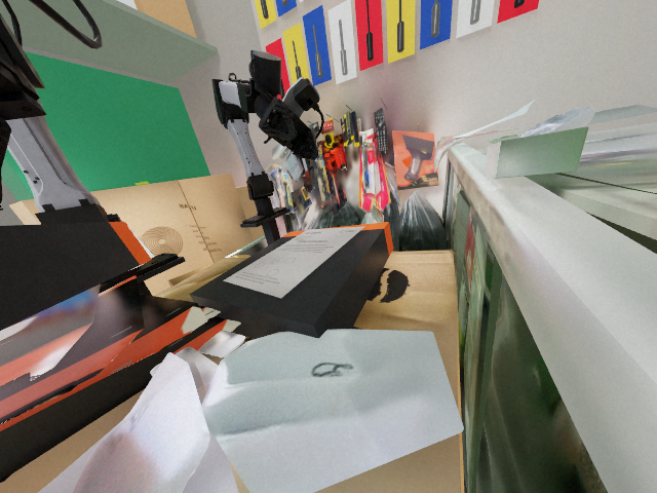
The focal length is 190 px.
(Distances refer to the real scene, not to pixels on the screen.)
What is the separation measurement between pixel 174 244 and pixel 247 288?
3.583ft

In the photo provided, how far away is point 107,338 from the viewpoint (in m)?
0.124

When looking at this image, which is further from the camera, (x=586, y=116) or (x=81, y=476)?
(x=586, y=116)

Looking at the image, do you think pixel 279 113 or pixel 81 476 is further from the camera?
pixel 279 113

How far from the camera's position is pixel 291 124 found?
0.362 meters

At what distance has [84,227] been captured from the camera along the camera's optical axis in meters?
0.127

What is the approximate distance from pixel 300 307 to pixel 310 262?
0.227 ft

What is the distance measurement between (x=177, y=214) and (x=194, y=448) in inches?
48.29

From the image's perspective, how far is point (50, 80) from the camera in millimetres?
672

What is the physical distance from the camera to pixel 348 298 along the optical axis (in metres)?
0.156

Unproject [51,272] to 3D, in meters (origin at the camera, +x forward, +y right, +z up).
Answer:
(0.095, -0.136, -0.013)

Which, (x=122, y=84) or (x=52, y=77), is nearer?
(x=52, y=77)

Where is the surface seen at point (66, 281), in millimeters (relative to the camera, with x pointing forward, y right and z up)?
(99, -135, -18)

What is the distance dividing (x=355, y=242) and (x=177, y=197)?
1168mm

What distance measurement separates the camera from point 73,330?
10.3 centimetres

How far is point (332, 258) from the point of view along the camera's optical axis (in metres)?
0.200

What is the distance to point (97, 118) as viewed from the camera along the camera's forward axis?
769mm
